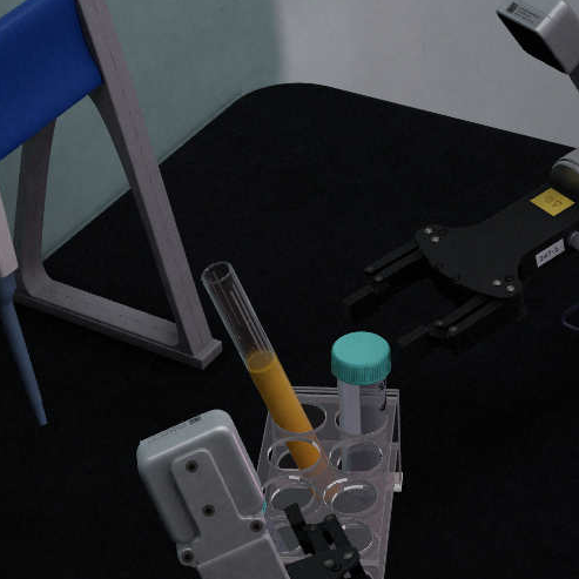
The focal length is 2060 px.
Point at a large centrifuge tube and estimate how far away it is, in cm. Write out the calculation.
Location: (362, 410)
Edges: (338, 406), (386, 405)
Size in the image = sqrt((386 - 338)**2 + (406 - 405)**2) = 48 px
Physical size ~ 2.8 cm
Distance = focal length * physical size / size in the image = 2060 * 2.8 / 48 = 120.2 cm
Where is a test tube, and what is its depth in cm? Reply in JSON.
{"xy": [261, 348], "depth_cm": 115.8}
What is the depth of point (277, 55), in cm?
168.6
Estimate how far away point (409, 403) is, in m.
1.32
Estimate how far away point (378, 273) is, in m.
1.20
